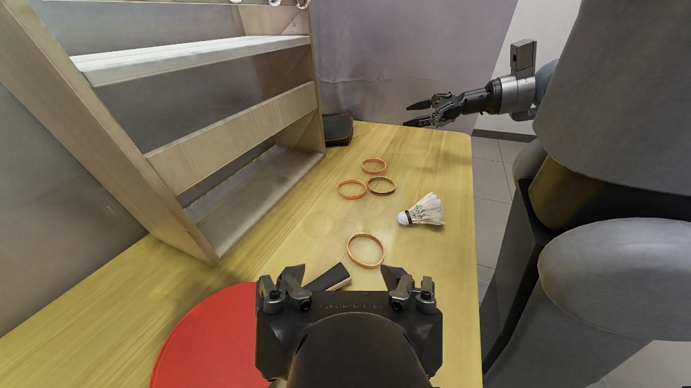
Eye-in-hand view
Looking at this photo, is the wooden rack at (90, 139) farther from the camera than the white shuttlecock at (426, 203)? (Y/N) N.
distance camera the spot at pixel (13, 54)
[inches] 7.4 in.
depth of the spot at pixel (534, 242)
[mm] 277 mm.
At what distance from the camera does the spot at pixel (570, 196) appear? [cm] 24.6 cm.
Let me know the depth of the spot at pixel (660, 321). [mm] 200 mm.
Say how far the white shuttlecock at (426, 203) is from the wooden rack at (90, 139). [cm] 46.6 cm.
